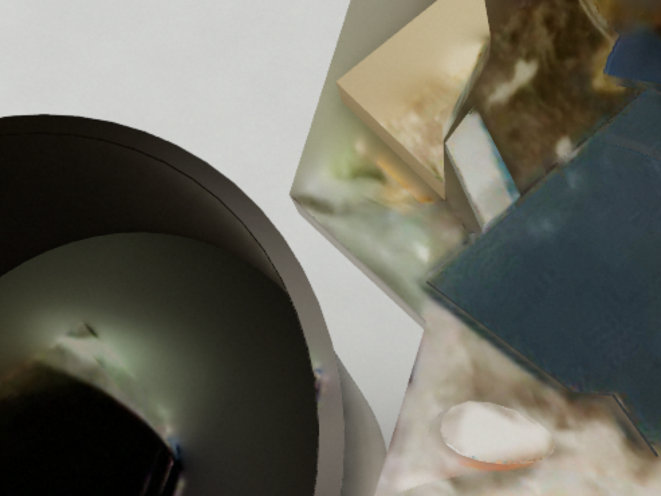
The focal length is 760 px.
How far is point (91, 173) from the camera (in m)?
0.632
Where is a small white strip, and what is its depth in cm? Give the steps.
Pixel: (487, 200)
Opposite edges: (458, 178), (501, 156)
Span in pixels = √((501 − 458)² + (178 − 156)²) = 48 px
Actual span ≈ 2.6 cm
Distance = focal length × actual span ÷ span in pixels = 760 × 2.6 ÷ 48 = 41.2 cm
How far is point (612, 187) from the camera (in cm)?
40.9
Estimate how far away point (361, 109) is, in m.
0.429
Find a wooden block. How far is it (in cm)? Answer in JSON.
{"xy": [401, 95], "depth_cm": 42.3}
